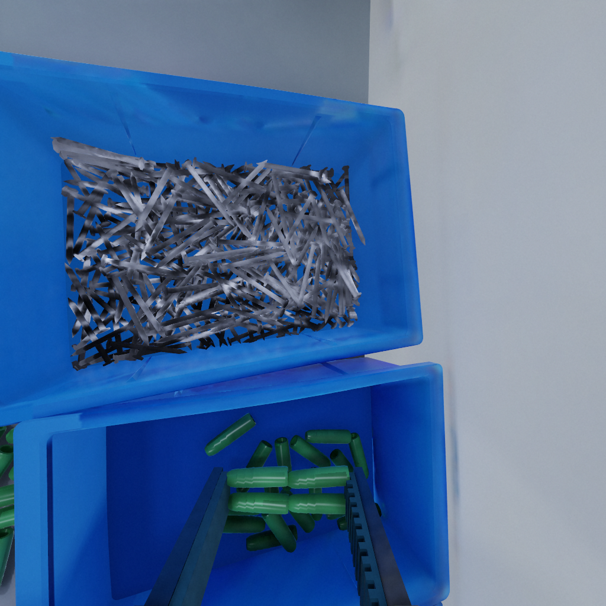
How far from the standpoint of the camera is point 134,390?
0.081 metres

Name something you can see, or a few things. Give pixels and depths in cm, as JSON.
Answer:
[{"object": "nail", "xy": [176, 253], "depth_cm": 11.0}, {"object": "green plug", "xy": [261, 453], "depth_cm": 13.0}, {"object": "silver screws", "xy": [108, 308], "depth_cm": 11.2}]

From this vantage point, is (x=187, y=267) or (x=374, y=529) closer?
(x=374, y=529)

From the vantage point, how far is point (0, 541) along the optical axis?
0.335ft

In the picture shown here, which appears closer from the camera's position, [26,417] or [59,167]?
[26,417]

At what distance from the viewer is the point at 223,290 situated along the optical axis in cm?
11.8

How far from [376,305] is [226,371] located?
0.076 metres

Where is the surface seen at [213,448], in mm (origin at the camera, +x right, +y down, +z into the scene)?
(-40, 65, 124)

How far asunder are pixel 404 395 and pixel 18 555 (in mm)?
137

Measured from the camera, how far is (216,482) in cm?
10.4

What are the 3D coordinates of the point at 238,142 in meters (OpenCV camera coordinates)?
(-0.027, -0.067, 0.117)

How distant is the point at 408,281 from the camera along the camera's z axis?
0.371 feet

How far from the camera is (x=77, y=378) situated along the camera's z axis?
9.7 cm

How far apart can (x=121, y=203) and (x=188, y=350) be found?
0.217ft

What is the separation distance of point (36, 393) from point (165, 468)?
0.065 m

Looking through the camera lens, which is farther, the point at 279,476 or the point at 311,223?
the point at 311,223

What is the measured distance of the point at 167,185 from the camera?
0.394 ft

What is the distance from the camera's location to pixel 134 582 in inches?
4.68
